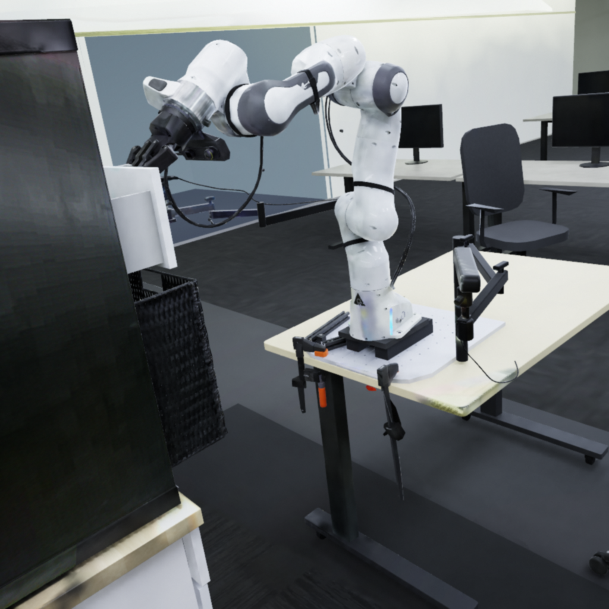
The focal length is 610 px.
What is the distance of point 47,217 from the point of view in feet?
2.65

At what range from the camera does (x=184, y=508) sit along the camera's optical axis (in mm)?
1039

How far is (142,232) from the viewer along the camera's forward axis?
96.6 cm

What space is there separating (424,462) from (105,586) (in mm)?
1766

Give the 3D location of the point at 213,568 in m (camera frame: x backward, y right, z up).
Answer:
(-2.076, -0.313, -0.905)

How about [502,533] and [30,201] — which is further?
[502,533]

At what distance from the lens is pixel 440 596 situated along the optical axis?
1.76 meters

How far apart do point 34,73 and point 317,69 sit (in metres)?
0.61

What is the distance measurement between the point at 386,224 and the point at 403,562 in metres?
1.09

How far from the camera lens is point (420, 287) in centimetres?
221.4

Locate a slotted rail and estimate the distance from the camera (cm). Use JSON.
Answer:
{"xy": [329, 326], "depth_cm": 187.0}

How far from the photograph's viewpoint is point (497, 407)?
2591 mm

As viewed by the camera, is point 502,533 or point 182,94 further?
point 502,533

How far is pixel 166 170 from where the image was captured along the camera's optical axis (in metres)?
1.29

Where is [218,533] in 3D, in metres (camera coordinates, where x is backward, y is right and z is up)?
(-2.238, -0.318, -0.846)

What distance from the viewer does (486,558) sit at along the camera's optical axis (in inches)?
77.70

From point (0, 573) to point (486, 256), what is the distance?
2.08m
